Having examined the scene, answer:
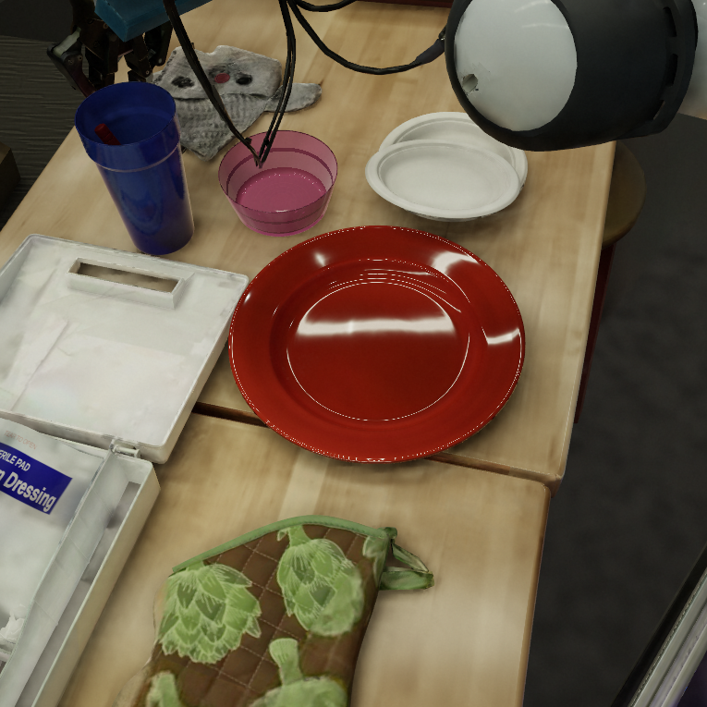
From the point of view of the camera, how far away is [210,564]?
616 millimetres

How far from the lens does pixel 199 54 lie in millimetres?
1015

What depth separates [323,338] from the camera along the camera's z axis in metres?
0.76

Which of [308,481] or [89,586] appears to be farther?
[308,481]

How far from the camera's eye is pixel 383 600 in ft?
2.05

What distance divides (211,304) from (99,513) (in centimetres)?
22.9

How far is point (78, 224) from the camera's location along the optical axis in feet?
2.83

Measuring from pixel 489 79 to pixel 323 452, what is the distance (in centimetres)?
35.2

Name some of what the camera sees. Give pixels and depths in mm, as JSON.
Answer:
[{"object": "red plate", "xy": [399, 378], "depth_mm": 733}, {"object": "pink bowl", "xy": [309, 187], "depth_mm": 880}, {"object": "white open case", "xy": [79, 355], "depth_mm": 755}, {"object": "blue cup", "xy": [144, 212], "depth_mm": 777}, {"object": "white oval plate", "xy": [426, 191], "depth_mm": 834}]

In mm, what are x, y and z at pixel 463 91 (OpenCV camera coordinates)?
(55, -132, 423)

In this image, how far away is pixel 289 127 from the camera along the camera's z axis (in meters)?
0.94

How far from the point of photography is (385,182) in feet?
2.75

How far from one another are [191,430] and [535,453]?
0.29m

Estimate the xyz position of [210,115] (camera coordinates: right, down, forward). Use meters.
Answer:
(-0.162, -0.268, 0.948)

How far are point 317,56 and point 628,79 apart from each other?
27.70 inches

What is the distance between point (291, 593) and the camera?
60.3cm

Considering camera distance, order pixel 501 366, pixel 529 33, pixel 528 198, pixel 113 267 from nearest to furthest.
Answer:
pixel 529 33
pixel 501 366
pixel 113 267
pixel 528 198

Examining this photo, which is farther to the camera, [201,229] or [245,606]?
[201,229]
